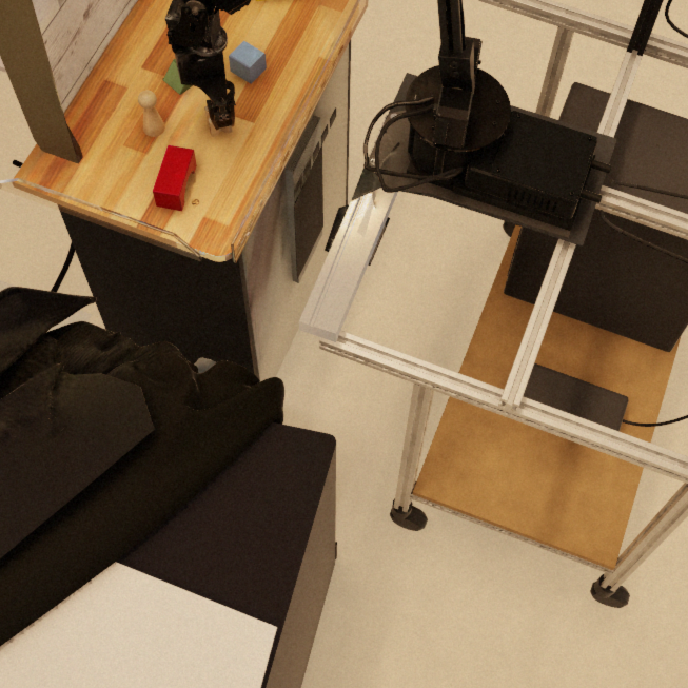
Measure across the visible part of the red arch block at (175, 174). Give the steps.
Physical size ≈ 6.8 cm
Edges: (165, 207), (184, 147)
Apparent size = sqrt((184 - 165)^2 + (207 - 147)^2) = 63 px
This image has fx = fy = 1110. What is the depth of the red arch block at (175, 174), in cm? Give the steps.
Distance = focal length * physical size / apparent size = 1110 * 6.8 / 63 = 119.8 cm
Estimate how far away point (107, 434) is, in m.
1.06
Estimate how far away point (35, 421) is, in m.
1.07
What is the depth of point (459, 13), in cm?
101.5
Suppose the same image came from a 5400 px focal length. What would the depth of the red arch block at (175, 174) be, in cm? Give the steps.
Distance = focal length * physical size / apparent size = 5400 * 6.8 / 63 = 582.9 cm
